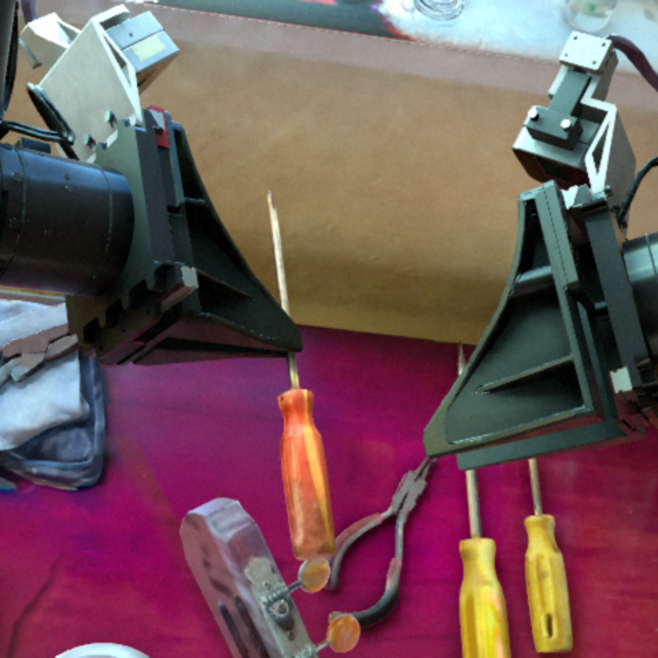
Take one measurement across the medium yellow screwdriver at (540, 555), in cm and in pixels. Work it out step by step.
Real size ≈ 2.5 cm
Edges: (525, 557), (561, 553)
Apparent size = √((561 − 525)² + (557 − 553)²) = 36 px
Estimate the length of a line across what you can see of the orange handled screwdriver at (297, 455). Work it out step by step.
Real size ≈ 2.0 cm
Edges: (281, 457), (324, 452)
Apparent size = √((324 − 281)² + (457 − 452)²) = 43 px
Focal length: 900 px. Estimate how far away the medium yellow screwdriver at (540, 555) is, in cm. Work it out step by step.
Depth = focal length × real size / apparent size = 900 × 2.5 / 36 = 62.5 cm
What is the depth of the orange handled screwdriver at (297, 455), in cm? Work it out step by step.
Depth = focal length × real size / apparent size = 900 × 2.0 / 43 = 41.9 cm
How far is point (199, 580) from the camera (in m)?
0.54
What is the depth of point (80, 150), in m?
0.42
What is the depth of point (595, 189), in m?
0.39
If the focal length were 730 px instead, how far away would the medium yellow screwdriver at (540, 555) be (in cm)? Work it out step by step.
Depth = focal length × real size / apparent size = 730 × 2.5 / 36 = 50.7 cm
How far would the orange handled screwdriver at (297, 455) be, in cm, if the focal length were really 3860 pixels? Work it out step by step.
Depth = focal length × real size / apparent size = 3860 × 2.0 / 43 = 179.5 cm
